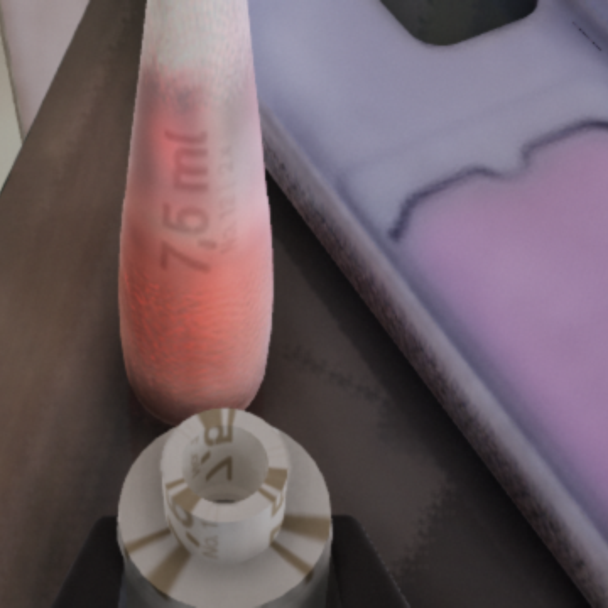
(1) How big is the sideways gap from the hand to the coral polish bottle located at (188, 193), and which way (cm)?
Solution: 0.4 left
(2) 7 centimeters forward along the gripper axis — would that still leave it short of the coral polish bottle located at (188, 193)? (yes/no)
Solution: No.
